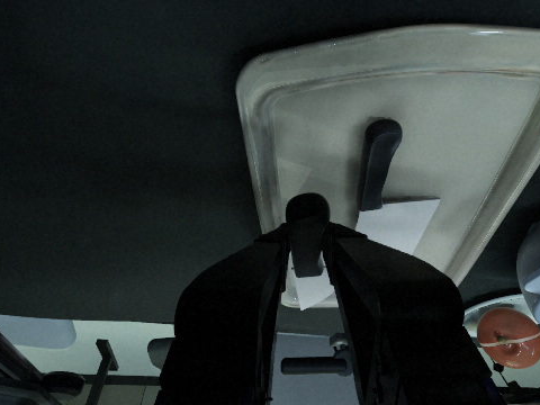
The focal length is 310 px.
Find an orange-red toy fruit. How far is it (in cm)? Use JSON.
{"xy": [503, 329], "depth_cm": 28.8}
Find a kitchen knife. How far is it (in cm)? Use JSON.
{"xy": [304, 214], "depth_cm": 11.4}
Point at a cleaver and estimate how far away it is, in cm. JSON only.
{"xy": [401, 218], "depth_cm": 19.7}
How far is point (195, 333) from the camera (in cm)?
7.2
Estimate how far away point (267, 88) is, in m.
0.13
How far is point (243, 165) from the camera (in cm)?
17.1
